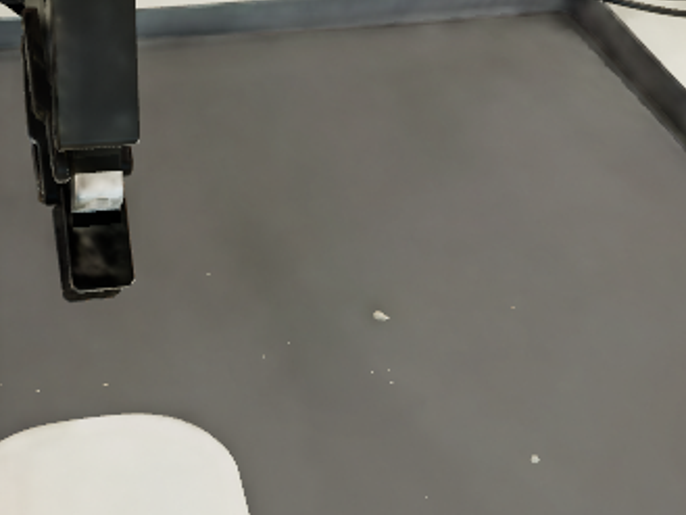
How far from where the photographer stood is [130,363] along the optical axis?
0.398 metres

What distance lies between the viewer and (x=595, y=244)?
51.0 centimetres

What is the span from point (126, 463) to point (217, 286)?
0.337ft

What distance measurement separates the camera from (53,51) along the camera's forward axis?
26.6 centimetres

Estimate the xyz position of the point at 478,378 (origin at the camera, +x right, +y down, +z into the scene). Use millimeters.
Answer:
(59, 54, 436)

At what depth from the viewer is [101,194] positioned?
0.290 metres

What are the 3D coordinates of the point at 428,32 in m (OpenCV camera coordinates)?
(0.057, -0.153, 0.614)

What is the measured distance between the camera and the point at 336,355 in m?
0.427

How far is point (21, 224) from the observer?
43.4 cm

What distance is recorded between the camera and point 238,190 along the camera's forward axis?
48.1 centimetres

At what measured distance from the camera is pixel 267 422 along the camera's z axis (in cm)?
39.6

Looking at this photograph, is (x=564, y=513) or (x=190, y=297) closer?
(x=564, y=513)

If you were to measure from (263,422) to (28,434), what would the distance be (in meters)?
0.100

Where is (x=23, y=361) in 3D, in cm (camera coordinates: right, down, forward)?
(-14.1, 4.7, 38.6)

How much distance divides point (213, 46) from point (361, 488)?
0.980 feet

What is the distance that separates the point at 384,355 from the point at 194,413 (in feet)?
0.311

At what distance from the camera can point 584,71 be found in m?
0.616

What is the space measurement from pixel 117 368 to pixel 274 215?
124mm
